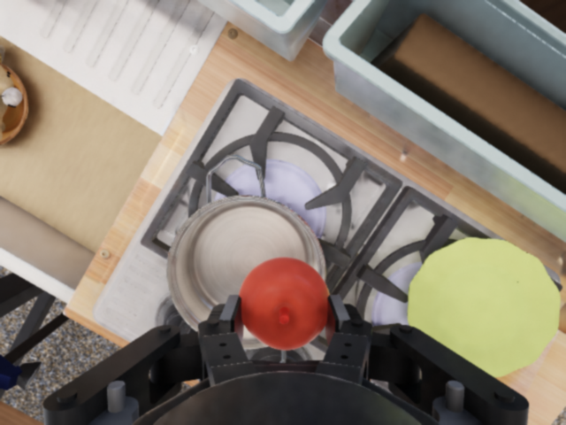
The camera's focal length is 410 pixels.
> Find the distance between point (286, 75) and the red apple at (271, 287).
Approximately 168 mm.
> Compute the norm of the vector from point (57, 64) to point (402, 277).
About 293 mm, straight-line.
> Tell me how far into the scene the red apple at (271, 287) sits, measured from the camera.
Estimated at 191 mm.
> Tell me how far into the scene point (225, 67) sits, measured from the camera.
293 mm, roughly.
